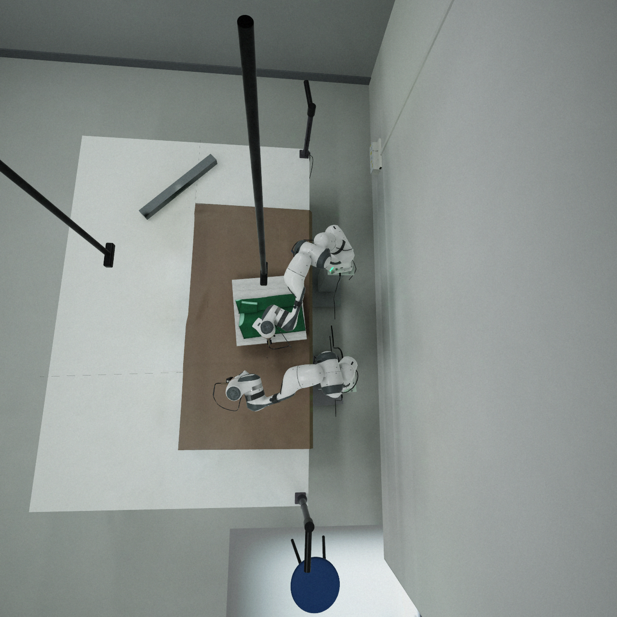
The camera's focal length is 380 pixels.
what depth is the bar seen at (159, 200) at
Answer in meters. Number only.
2.5
Please identify which of the spot at pixel (228, 355) and the spot at pixel (352, 446) is nearest the camera.
spot at pixel (228, 355)
Pick the farther one: the spot at pixel (380, 164) or the board seen at (251, 288).
spot at pixel (380, 164)
depth from camera for the blue disc seen at (317, 590)
Answer in meters. Number only.
2.4
